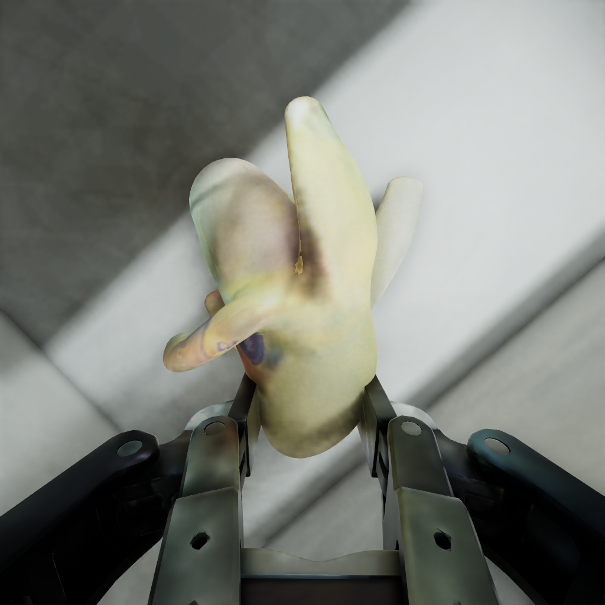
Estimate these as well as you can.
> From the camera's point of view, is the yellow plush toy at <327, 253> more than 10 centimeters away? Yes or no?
no
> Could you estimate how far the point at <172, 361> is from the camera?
7.7 centimeters
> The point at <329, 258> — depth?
8.1 centimeters
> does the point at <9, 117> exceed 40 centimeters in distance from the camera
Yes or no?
no
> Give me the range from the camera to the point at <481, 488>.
6.3 centimeters
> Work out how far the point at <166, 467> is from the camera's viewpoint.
6.7 centimeters
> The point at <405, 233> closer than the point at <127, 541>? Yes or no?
no
